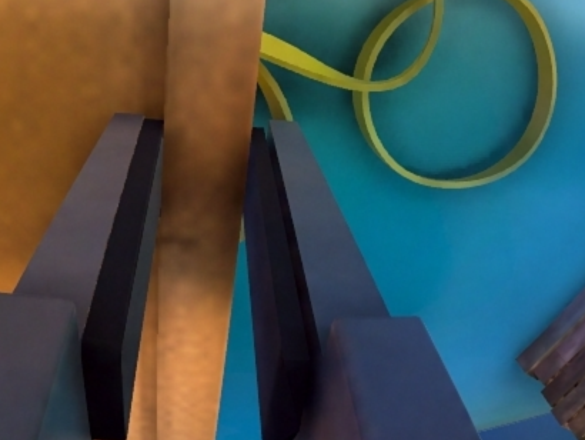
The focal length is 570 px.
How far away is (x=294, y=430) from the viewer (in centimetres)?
4.3

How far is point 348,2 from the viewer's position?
0.491 ft

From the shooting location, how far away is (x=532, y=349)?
0.837ft

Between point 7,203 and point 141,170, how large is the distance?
0.106 feet

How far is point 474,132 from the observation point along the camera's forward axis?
0.184 m

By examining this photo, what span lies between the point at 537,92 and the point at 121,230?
17.2 centimetres

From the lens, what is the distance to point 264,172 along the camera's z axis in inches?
2.63

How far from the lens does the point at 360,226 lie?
0.630 ft

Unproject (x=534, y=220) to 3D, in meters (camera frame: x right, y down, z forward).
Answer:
(0.097, 0.002, 0.215)

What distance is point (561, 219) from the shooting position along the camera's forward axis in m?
0.219

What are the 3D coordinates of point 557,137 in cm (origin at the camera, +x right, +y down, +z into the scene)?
(10.0, -2.8, 19.6)

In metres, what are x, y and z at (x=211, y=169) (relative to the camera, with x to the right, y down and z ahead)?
(-0.011, -0.007, 0.077)

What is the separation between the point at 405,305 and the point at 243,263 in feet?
0.232

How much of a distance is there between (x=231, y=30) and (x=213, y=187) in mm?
22

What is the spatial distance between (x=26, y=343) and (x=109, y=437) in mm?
17

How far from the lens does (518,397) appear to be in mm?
285

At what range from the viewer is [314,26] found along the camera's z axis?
0.151m
